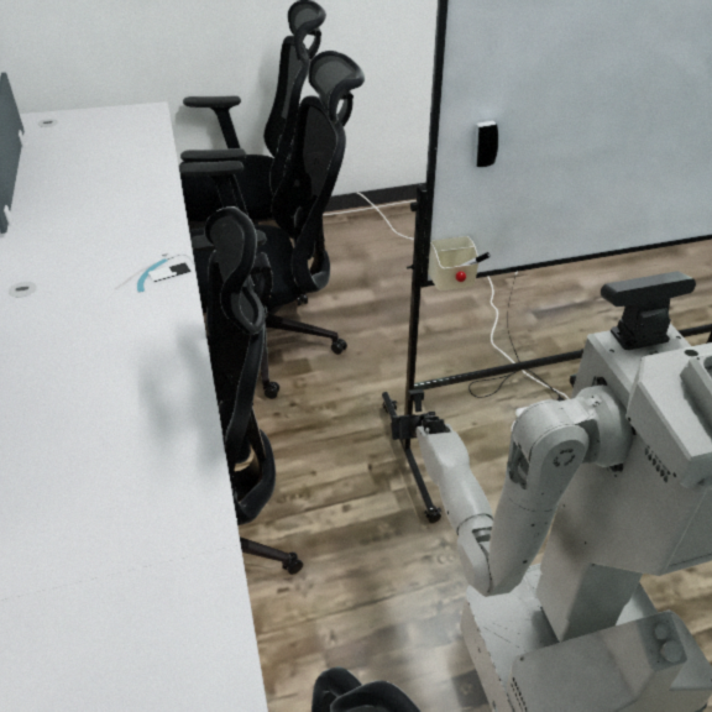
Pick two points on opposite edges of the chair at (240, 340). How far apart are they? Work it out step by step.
Physical size ≈ 84.0 cm
Opposite edges: (237, 207), (246, 524)
Size in pixels = sqrt((246 - 237)^2 + (524 - 207)^2) = 317 px
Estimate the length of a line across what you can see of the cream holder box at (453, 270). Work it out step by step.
Physical size ≈ 14.7 cm
Opposite edges: (449, 238), (456, 288)
Size in pixels = sqrt((456 - 449)^2 + (288 - 238)^2) = 50 px
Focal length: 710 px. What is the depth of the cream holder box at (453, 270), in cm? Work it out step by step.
Depth = focal length * physical size / size in pixels = 710 * 14.7 / 50 = 208.7 cm
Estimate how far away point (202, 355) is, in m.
1.99
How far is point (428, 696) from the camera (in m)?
2.05
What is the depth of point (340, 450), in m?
2.71
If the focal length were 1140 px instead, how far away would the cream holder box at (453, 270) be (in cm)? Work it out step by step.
Depth = focal length * physical size / size in pixels = 1140 * 14.7 / 50 = 335.2 cm
